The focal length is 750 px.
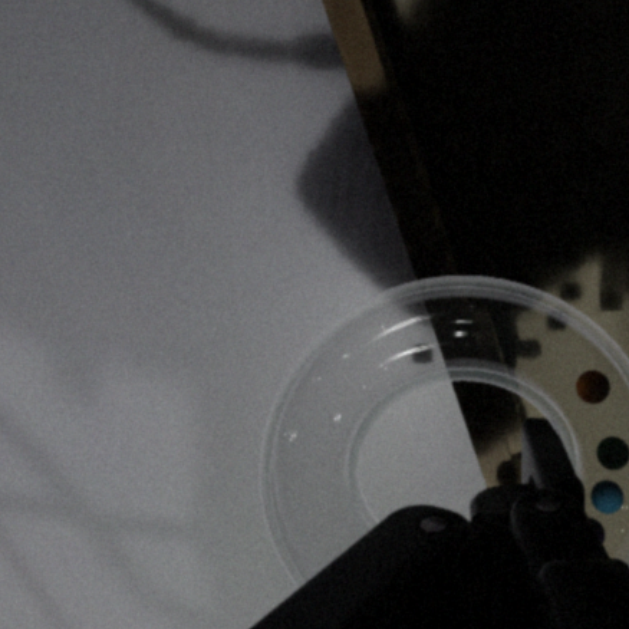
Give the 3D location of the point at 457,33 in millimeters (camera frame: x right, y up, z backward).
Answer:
(43, 85, -218)

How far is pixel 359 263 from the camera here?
24.5cm

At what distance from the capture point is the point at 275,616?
0.097m

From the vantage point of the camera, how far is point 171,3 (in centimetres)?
23.3

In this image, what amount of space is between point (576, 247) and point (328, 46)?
0.099 metres

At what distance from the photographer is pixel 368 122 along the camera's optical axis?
180mm

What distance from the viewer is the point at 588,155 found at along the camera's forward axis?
0.220m

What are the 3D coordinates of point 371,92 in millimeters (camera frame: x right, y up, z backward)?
(14, 54, -178)

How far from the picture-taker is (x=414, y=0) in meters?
0.217

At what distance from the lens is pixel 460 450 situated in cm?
25.6

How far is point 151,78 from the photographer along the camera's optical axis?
240 mm
